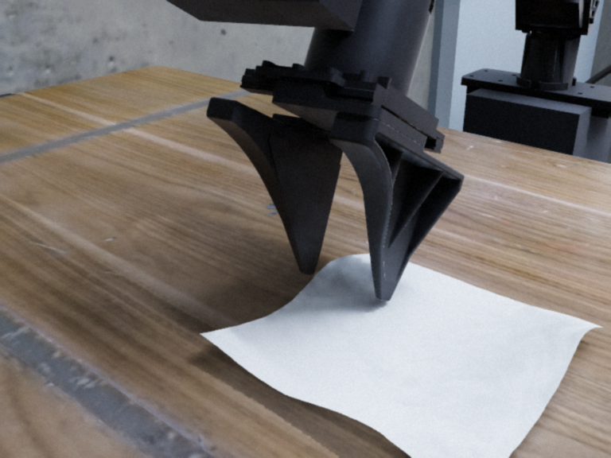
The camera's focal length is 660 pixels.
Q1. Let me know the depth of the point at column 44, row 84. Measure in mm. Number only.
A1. 858

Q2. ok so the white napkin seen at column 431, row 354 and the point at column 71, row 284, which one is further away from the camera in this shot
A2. point at column 71, row 284

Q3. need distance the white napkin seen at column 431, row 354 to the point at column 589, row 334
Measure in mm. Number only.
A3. 91

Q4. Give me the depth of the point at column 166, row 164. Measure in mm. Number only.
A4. 592

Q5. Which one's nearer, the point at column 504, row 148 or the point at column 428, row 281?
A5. point at column 428, row 281

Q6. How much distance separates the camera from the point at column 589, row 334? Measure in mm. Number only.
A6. 352

